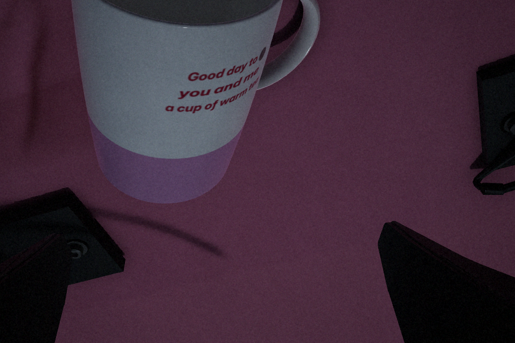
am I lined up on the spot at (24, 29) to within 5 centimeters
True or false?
False.

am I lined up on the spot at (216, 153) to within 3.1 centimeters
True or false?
False.

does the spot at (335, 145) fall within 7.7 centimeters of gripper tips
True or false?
False.

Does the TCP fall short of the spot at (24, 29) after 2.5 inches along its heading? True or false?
True.

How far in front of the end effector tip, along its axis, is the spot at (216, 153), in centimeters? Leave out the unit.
7.4

